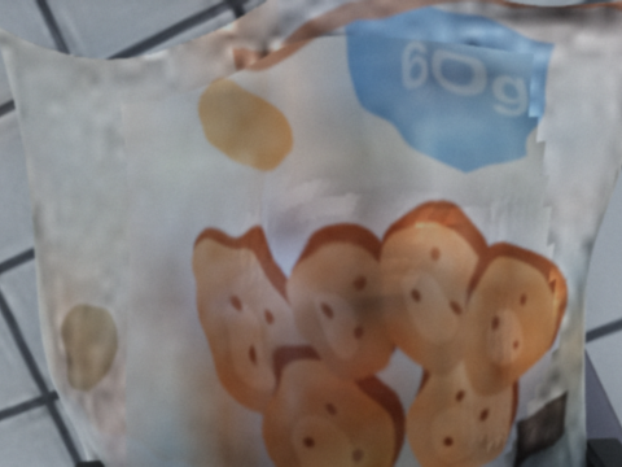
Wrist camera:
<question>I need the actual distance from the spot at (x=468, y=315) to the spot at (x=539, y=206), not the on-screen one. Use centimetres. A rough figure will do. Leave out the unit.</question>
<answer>2</answer>
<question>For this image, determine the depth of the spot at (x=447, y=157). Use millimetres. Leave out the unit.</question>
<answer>123</answer>
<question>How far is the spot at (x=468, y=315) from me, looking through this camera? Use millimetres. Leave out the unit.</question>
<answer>119</answer>
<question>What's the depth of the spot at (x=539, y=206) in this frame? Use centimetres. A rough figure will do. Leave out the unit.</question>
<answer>13</answer>
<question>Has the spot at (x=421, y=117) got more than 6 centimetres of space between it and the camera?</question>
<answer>Yes.</answer>
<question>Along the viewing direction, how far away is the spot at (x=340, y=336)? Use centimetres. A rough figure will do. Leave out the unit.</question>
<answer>12</answer>
